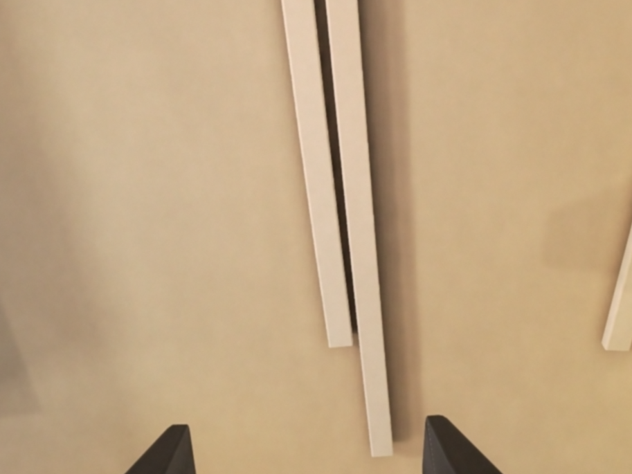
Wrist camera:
- nearer to lens (the spot at pixel x=23, y=268 / the spot at pixel x=282, y=454): spot at pixel x=23, y=268
- depth gap the spot at pixel x=96, y=439 vs the spot at pixel x=482, y=300 (centimeters): 3
- the spot at pixel x=579, y=37 depth value (centimeters): 13
- 3D distance between the spot at pixel x=482, y=300 and the spot at pixel x=282, y=454 (centimeters): 7
